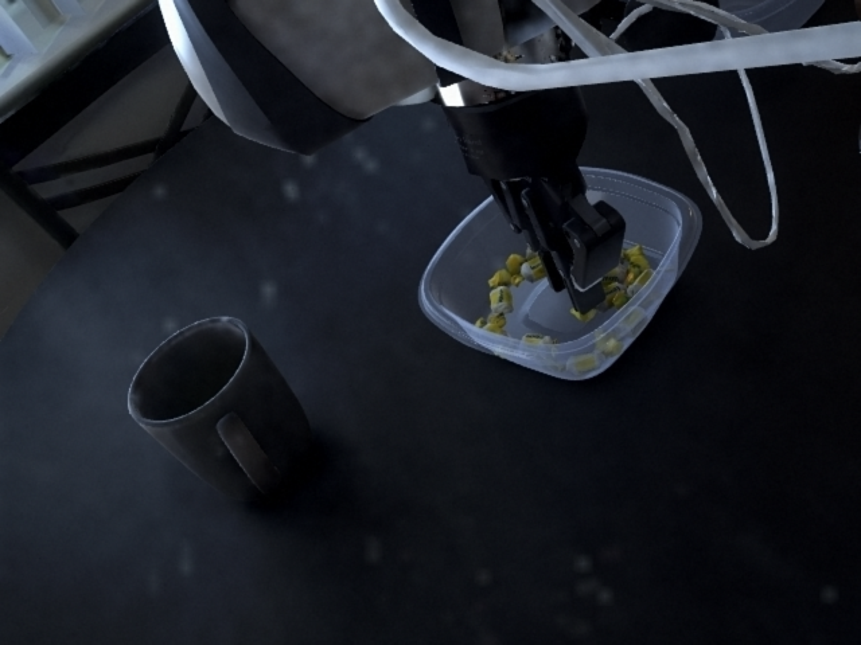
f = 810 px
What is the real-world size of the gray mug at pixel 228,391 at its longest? 12.9cm
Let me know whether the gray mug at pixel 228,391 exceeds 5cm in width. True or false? true
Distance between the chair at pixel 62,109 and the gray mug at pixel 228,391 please 72.8cm
